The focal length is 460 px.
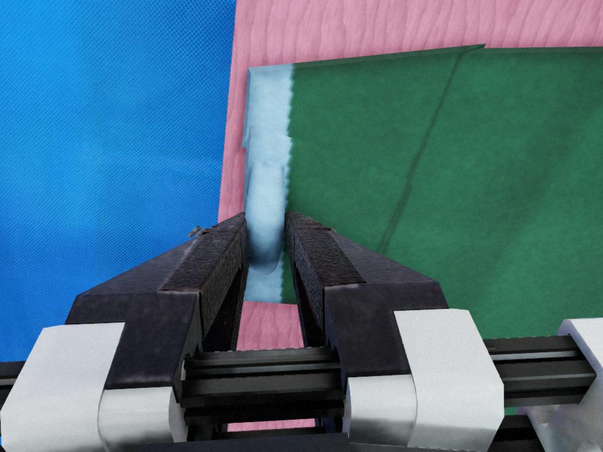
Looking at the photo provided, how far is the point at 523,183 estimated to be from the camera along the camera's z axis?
17.0cm

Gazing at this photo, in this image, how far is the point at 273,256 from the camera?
154 millimetres

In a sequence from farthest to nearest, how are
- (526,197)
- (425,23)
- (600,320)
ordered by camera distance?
(526,197), (425,23), (600,320)

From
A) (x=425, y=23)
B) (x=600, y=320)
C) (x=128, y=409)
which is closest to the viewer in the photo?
(x=128, y=409)

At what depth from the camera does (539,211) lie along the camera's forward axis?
0.580 feet

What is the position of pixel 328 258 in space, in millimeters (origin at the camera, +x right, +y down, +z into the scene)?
(6, 8, 107)

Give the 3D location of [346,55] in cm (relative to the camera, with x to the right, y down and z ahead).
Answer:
(1.5, -5.5, 14.6)

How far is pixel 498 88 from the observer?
15.0cm

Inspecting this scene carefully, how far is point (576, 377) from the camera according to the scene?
0.284ft

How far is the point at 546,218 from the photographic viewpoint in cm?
17.8

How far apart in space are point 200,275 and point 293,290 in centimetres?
9.4

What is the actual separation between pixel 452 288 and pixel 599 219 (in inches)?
2.50

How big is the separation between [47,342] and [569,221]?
7.17 inches

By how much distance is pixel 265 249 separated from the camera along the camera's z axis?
0.494 ft

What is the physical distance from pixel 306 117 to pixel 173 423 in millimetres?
104

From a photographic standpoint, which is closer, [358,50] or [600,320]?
[600,320]

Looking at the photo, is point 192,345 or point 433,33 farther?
point 433,33

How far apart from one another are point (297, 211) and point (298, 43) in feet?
0.189

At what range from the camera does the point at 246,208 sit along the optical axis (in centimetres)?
15.1

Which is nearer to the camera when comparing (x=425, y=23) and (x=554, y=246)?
(x=425, y=23)

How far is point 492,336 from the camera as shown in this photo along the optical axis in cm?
21.2

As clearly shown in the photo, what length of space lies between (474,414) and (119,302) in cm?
6.7

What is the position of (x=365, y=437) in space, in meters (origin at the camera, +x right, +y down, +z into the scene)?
(0.011, 0.036, 0.078)
